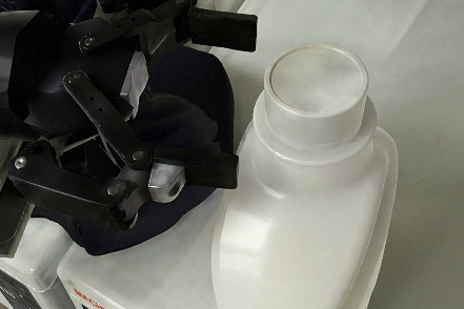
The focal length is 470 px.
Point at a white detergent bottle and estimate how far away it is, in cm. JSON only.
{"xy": [297, 243], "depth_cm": 23.5}
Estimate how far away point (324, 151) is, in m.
0.219
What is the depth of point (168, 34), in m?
0.271
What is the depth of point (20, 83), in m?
0.236
